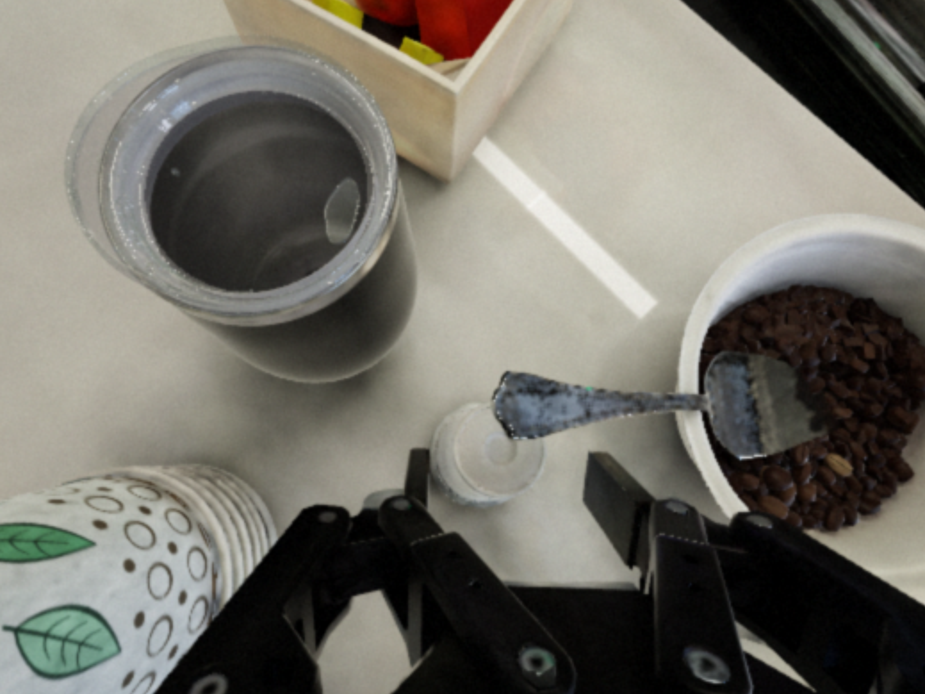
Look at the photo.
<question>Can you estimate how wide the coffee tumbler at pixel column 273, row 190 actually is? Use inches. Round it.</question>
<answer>3</answer>
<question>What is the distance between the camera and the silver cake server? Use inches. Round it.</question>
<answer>5</answer>
